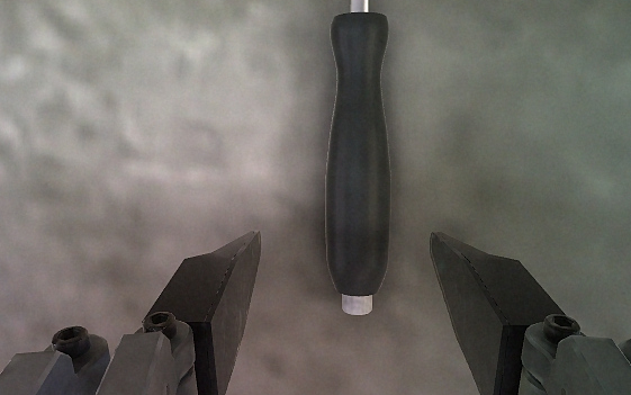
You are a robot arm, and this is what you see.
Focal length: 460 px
Prompt: Depth estimate for the black handled screwdriver at (359, 48), please. [centimeters]
Response: I'd say 14.0 cm.

Prompt: How much greater is the camera distance to point (336, 217) than to point (532, 279) in centimeters?
Response: Around 5.1 cm deeper.

Prompt: In this picture, how far from the camera is point (90, 387) in centimeters?
Response: I'd say 7.0 cm.

Prompt: Estimate how far from the lens point (369, 270) is. [centimeters]
Response: About 14.8 cm.

Prompt: Which has more distance from the camera: point (333, 171) or point (574, 386)?
Response: Point (333, 171) is the farther one.

Prompt: Distance from point (369, 270) to the black handled screwdriver at (359, 48) in centimeters?
Response: Close to 6.8 cm.

Prompt: Depth to point (341, 216), please. [centimeters]
Response: 14.6 cm.

Prompt: Estimate the real-world distance between point (336, 217) and point (333, 171). [centimeters]
Response: Estimated: 1.5 cm.

